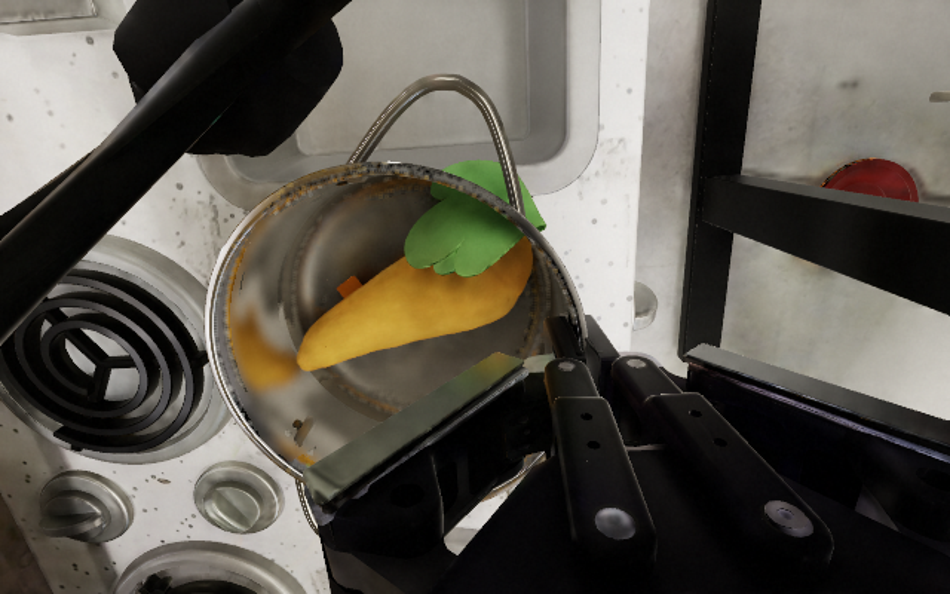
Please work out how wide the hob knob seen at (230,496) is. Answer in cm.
3.4 centimeters.

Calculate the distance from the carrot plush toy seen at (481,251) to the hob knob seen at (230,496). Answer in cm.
23.2 centimeters.

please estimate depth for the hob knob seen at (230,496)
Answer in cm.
26.9 centimeters.

